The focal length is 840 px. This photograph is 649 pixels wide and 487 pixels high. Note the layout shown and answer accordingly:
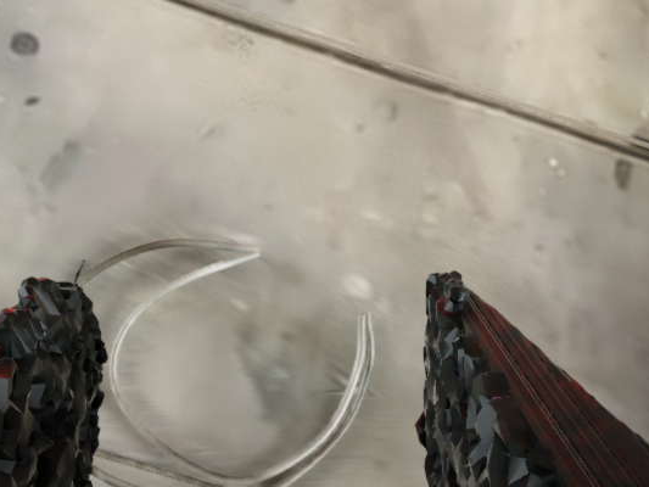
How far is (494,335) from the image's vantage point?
7.4 centimetres

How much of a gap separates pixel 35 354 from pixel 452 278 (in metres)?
0.040

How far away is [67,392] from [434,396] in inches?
1.44

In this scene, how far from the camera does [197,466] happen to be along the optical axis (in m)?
0.200

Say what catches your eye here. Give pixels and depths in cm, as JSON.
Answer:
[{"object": "open metal ring", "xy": [284, 465], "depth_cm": 20.2}]

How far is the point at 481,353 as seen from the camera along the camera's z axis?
7.1 cm

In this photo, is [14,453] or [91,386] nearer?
[14,453]

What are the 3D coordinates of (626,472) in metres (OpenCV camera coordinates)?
(0.019, 0.014, 0.052)

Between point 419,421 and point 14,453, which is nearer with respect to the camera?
point 14,453

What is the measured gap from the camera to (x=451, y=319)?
0.259ft

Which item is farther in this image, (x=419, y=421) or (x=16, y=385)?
(x=419, y=421)

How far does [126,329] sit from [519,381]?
0.506 ft

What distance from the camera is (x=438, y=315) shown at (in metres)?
0.081

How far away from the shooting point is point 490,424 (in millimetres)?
65

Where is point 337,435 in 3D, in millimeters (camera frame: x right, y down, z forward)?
(3, 48, 208)

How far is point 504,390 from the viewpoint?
0.209ft

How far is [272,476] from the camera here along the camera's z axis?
202mm
